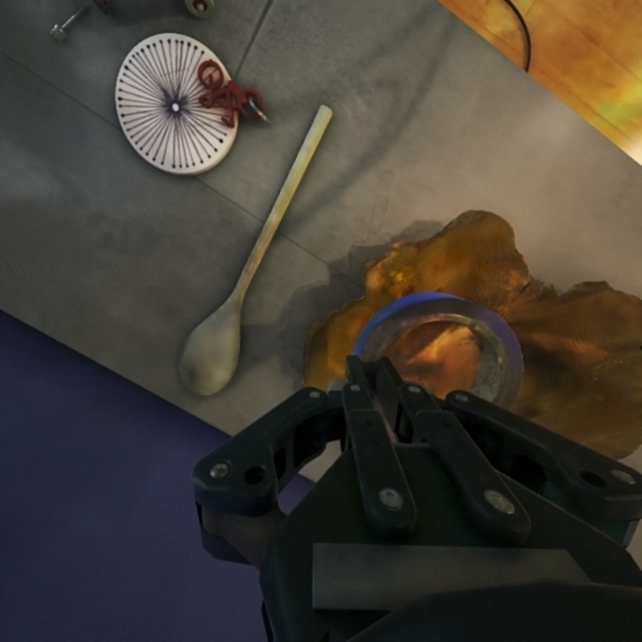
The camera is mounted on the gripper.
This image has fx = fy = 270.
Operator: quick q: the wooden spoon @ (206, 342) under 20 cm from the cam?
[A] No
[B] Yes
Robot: A
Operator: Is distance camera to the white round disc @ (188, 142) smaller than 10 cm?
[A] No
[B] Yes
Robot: A
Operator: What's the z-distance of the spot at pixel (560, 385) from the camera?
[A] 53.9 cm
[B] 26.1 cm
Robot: B
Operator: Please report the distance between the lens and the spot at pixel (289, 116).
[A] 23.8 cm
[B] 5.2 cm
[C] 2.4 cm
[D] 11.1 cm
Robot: A
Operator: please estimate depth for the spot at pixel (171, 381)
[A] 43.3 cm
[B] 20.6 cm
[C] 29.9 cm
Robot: C
